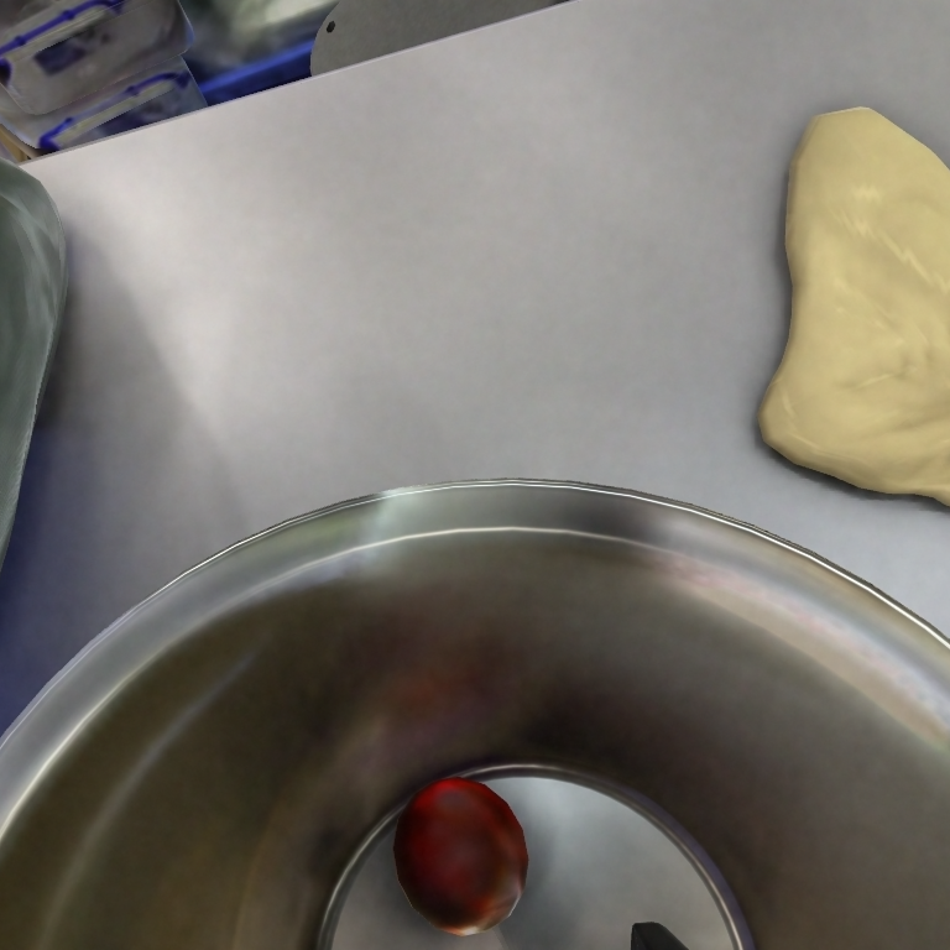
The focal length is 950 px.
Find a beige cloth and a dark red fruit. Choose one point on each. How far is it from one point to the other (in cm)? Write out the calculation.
Beige cloth: pixel (888, 292), depth ~ 23.9 cm
Dark red fruit: pixel (449, 829), depth ~ 19.8 cm
Gap across the image ~ 16.3 cm
Depth gap = 23.9 - 19.8 = 4.1 cm
Distance = sqrt(gap across the image**2 + depth gap**2) = sqrt(16.3**2 + 4.1**2) = 16.8 cm
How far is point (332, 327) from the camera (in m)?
0.274
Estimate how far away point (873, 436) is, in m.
0.231
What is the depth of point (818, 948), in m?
0.191
